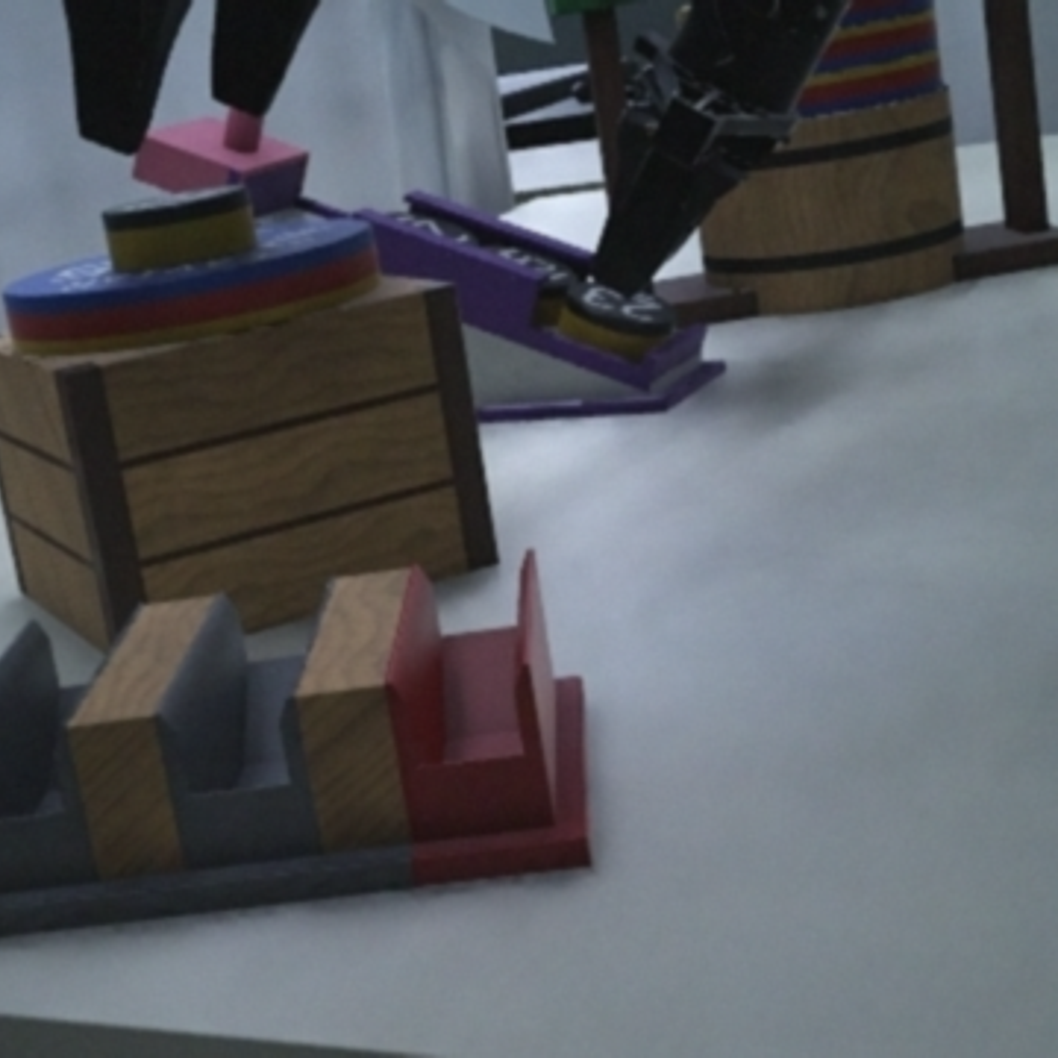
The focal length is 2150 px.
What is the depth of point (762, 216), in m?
1.075
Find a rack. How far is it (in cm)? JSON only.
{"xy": [227, 812], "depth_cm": 48.1}
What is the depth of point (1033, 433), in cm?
77.0
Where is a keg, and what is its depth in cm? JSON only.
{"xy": [847, 233], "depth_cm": 106.2}
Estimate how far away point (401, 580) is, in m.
0.550
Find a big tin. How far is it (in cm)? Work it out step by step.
Position in the image: (86, 324)
Opposite edges: (9, 323), (375, 255)
Apparent size = √((375 - 9)² + (323 - 255)²) = 372 px
Actual size ≈ 12.3 cm
Depth = focal length · actual size / apparent size = 2150 · 12.3 / 372 = 71.1 cm
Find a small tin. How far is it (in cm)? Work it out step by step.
Position in the image: (216, 216)
Opposite edges: (107, 243), (252, 214)
Apparent size = √((252 - 107)² + (243 - 214)²) = 148 px
Actual size ≈ 4.9 cm
Depth = focal length · actual size / apparent size = 2150 · 4.9 / 148 = 71.2 cm
